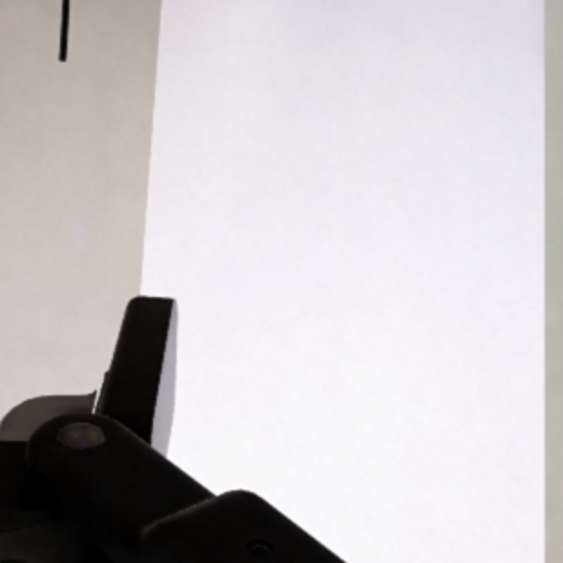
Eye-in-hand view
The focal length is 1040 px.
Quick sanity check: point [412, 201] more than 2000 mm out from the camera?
no

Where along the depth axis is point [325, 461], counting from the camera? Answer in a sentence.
I'd say 982 mm.

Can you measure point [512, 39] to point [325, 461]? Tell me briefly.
About 418 mm apart.

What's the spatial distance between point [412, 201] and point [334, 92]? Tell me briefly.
Roughly 200 mm.

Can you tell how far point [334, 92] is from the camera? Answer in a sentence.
It's 1064 mm away.

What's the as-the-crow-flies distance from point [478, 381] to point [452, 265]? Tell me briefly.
About 104 mm apart.

